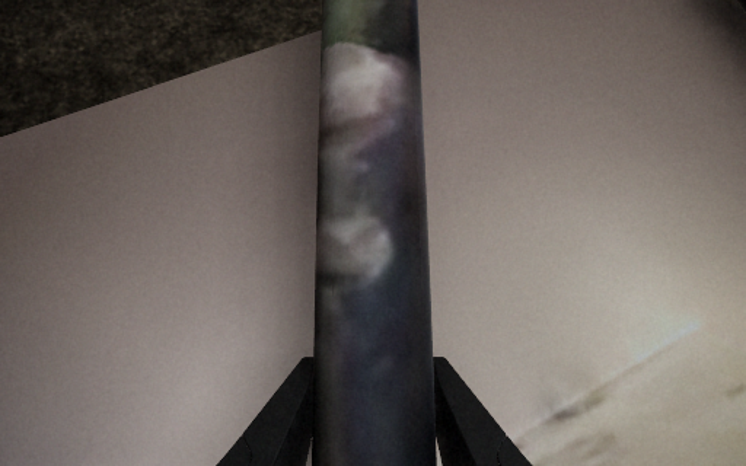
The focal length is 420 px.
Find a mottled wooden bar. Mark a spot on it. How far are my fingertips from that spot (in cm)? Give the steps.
Where the fingertips would meet: at (368, 369), depth: about 13.3 cm
Mottled wooden bar: at (367, 284), depth: about 11.4 cm
Ahead = object depth - fingertip depth = 11.4 - 13.3 = -1.9 cm
Right of the fingertips: about 0.0 cm
Down from the fingertips: about -2.9 cm
Distance = sqrt(ahead^2 + right^2 + down^2) = sqrt((-1.9)^2 + 0.0^2 + (-2.9)^2) = 3.5 cm
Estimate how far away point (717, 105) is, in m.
0.202
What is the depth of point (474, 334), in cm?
17.1
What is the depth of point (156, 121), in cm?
19.8
